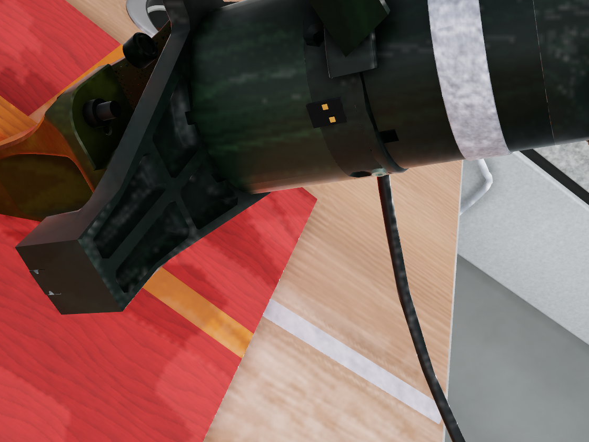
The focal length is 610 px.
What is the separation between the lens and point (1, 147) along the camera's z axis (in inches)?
7.33

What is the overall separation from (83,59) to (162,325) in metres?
0.140

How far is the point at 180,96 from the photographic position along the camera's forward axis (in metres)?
0.164

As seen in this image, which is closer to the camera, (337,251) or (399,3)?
(399,3)

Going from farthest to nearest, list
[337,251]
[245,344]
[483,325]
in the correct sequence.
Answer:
[483,325]
[337,251]
[245,344]

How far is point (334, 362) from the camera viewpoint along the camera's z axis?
0.309m

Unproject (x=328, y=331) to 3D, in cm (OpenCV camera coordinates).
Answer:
(1.8, 5.7, 31.9)

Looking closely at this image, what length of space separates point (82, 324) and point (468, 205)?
414 millimetres

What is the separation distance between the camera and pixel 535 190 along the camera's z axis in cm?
54.5

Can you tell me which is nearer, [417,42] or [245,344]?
[417,42]

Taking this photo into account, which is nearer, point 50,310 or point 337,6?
point 337,6

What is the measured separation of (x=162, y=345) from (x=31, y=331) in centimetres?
4.9

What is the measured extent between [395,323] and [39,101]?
21.9 centimetres

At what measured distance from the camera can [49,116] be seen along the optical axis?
0.155 m

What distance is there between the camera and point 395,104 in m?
0.147

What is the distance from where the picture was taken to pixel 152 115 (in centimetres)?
14.8

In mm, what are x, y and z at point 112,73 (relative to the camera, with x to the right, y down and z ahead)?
(-50, -40, 168)

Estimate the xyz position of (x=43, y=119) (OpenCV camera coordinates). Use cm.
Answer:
(-6.5, -2.6, 15.7)

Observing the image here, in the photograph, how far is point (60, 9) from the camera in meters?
0.305

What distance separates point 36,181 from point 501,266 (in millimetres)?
512

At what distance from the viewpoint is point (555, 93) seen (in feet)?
0.442

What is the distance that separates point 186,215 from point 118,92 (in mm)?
42

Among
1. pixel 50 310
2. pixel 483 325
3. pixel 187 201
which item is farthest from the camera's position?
pixel 483 325
